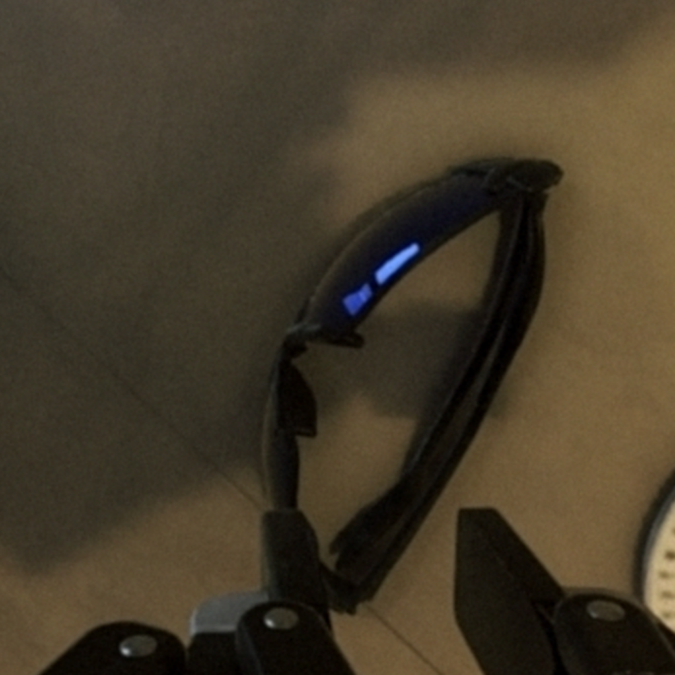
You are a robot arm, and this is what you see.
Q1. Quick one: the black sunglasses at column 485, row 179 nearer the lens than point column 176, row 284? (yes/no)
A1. Yes.

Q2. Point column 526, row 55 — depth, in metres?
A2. About 0.252 m.

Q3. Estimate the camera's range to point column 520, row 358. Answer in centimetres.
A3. I'd say 26.8 cm.

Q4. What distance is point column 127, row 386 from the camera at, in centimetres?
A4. Close to 29.6 cm.

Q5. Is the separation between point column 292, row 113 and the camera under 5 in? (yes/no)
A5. No.

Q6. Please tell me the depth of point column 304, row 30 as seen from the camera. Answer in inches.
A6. I'd estimate 10.3 in.

